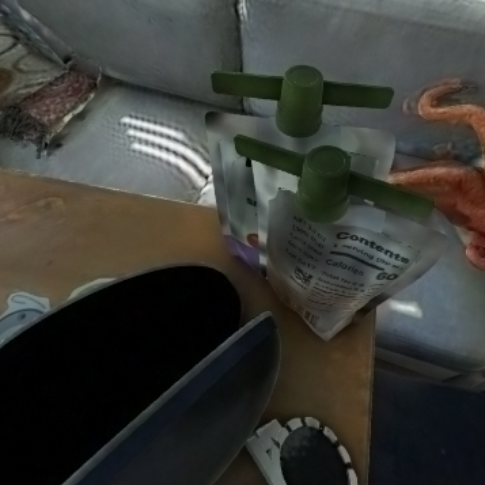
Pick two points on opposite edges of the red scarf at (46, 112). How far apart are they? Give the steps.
True span ≈ 37.2 cm
Edge pixels: (16, 143), (97, 62)
Span in pixels = √((97 − 16)² + (143 − 62)²) = 115 px
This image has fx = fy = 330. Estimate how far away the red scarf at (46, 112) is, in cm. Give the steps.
Depth = focal length × true span / span in pixels = 330 × 37.2 / 115 = 106.7 cm
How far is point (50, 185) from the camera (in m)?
0.250
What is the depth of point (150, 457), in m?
0.099
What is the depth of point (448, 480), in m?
0.597
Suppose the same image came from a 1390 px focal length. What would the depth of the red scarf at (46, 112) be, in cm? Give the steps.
Depth = focal length × true span / span in pixels = 1390 × 37.2 / 115 = 449.6 cm
